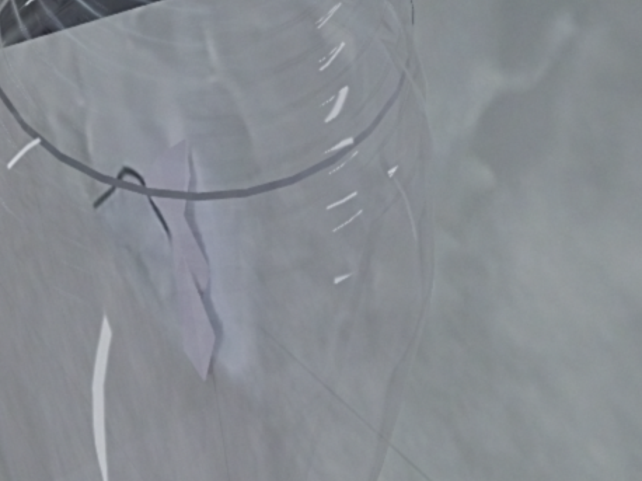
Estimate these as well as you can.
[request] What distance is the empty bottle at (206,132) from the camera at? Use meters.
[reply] I'd estimate 0.096 meters.
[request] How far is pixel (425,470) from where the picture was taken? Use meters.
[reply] It's roughly 1.144 meters from the lens.
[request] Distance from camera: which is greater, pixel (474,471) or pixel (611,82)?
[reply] Pixel (474,471) is more distant.
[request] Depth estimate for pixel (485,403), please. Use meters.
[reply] I'd estimate 0.992 meters.
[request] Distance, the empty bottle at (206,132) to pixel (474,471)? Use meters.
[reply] It comes to 1.004 meters.
